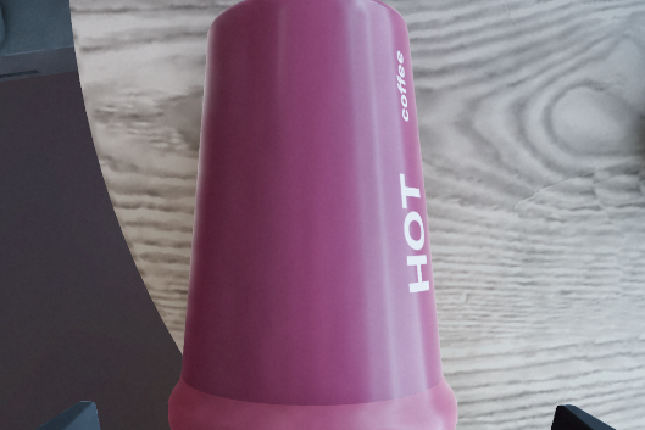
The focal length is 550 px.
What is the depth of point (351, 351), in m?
0.136
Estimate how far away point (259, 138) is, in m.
0.144
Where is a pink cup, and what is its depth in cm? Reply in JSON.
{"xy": [362, 322], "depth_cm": 13.8}
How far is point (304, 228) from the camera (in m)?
0.139
